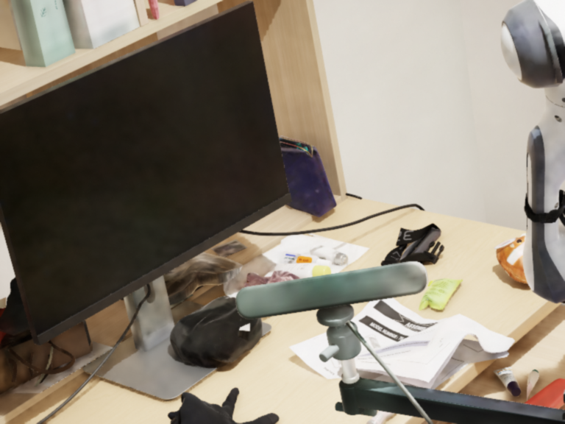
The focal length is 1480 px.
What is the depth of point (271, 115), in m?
2.40
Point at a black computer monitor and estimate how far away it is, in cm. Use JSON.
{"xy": [103, 168], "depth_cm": 217.4}
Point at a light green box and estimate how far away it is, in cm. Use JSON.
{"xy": [55, 40], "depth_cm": 227.1}
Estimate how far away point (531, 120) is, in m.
3.44
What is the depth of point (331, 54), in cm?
311.5
